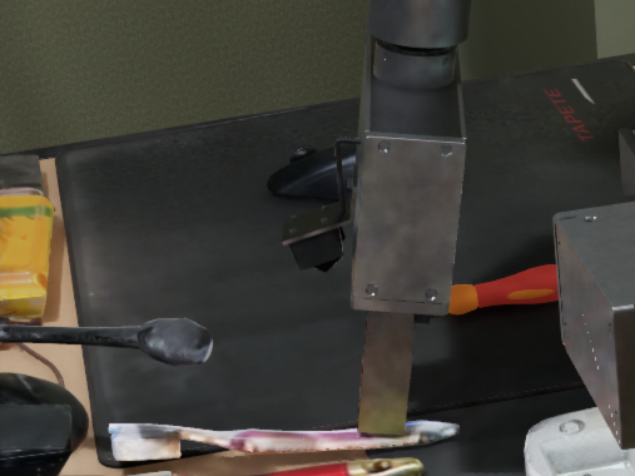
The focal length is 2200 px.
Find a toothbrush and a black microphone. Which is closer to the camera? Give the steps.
Toothbrush: at (134, 436), depth ≈ 110.9 cm
Black microphone: at (178, 351), depth ≈ 99.8 cm
Compare the depths: 99.8 < 110.9
Closer: black microphone
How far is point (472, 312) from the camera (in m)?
1.232
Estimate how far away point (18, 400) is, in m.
1.151
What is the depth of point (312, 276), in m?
1.301
